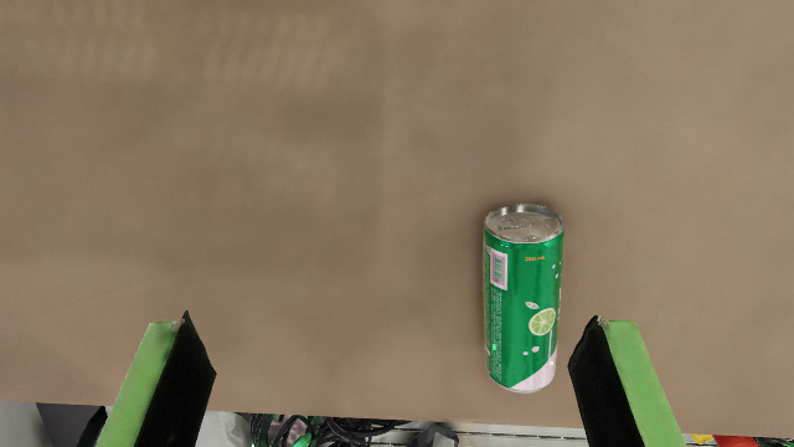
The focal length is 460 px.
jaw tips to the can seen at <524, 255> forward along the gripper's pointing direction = 12.2 cm.
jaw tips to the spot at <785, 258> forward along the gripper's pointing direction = 16.2 cm.
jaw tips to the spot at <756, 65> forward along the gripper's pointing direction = 20.3 cm.
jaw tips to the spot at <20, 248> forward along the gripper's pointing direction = 16.5 cm.
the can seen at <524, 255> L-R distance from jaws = 8.0 cm to the right.
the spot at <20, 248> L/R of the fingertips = Left.
